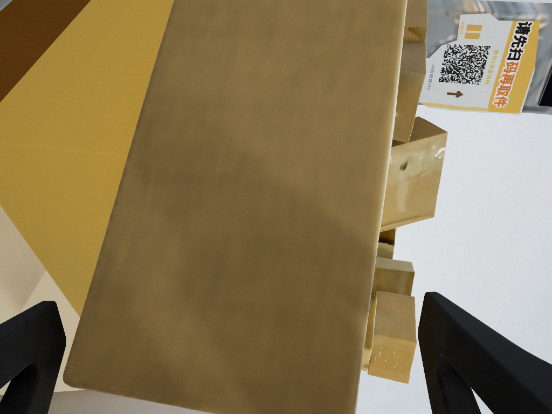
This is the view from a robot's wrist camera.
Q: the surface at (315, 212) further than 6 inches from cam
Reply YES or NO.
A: NO.
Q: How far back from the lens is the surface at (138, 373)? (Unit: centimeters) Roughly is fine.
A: 11 centimeters or so.
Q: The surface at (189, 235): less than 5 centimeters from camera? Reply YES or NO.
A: NO.
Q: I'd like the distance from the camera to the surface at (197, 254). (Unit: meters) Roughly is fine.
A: Approximately 0.11 meters.
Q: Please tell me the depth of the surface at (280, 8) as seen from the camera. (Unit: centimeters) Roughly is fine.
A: Close to 13 centimeters.
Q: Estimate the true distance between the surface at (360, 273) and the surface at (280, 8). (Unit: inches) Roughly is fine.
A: About 3 inches, straight-line.
